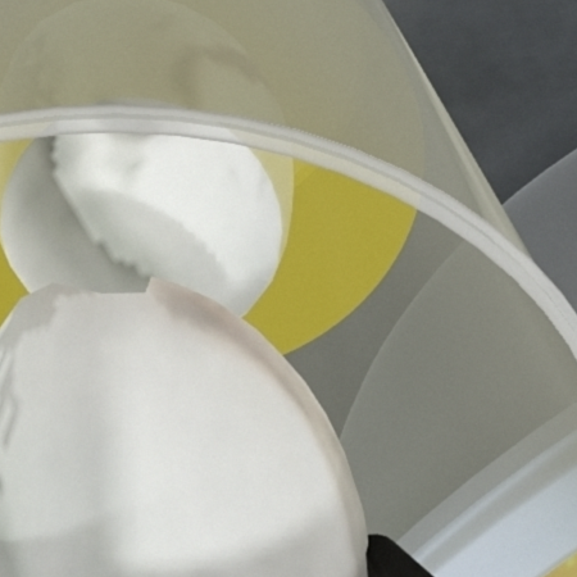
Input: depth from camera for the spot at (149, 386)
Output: about 9.5 centimetres
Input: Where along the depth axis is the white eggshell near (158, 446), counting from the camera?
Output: about 9.2 centimetres
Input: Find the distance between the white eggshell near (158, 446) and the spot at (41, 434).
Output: about 0.9 centimetres
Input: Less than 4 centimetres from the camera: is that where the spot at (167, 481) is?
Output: no
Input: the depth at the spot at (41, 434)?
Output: about 9.3 centimetres
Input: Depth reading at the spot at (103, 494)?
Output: about 9.0 centimetres
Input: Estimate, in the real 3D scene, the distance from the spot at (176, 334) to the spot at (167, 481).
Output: about 1.5 centimetres
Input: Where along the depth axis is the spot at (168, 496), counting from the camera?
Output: about 9.0 centimetres
